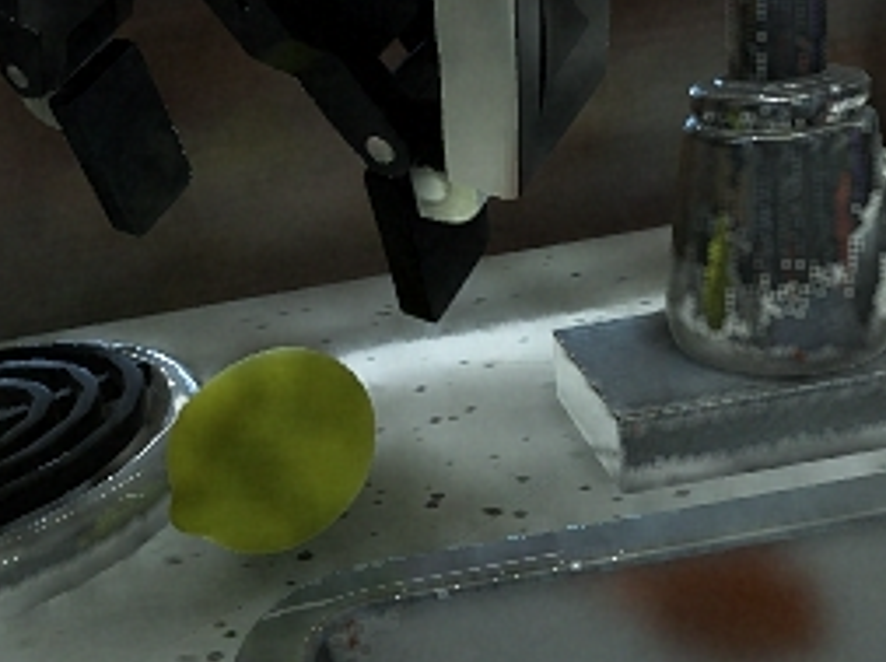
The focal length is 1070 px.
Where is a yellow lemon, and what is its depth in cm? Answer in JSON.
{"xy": [253, 439], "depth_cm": 20.2}
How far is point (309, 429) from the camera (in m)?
0.21
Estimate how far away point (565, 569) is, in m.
0.20
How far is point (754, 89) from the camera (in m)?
0.21
